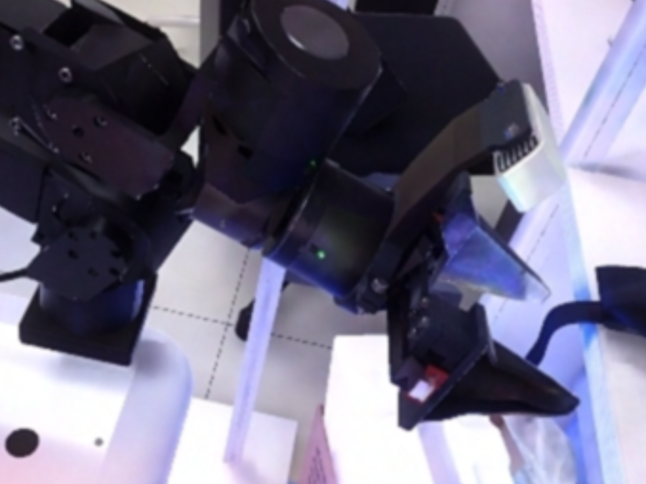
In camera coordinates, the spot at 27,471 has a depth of 16.9 inches.
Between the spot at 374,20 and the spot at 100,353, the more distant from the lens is the spot at 374,20.
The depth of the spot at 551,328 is 26.1 inches.
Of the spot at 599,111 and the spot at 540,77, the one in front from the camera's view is the spot at 599,111.
